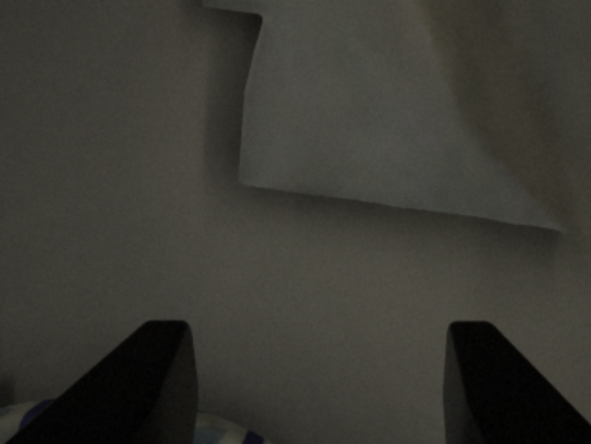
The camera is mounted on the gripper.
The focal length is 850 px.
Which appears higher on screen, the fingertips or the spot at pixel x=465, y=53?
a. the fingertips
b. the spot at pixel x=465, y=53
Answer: b
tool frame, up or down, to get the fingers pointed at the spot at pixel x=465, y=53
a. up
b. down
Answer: b
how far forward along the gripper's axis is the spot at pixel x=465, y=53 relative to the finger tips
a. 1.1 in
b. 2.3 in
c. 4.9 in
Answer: c
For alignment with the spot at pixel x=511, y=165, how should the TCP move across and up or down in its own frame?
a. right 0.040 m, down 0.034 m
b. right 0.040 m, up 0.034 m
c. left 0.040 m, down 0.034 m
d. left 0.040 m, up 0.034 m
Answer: a
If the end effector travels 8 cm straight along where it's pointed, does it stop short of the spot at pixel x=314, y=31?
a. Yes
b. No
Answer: a
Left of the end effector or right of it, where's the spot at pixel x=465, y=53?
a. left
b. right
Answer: b
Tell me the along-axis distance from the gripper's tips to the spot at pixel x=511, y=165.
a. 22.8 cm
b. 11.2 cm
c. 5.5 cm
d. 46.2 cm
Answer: b
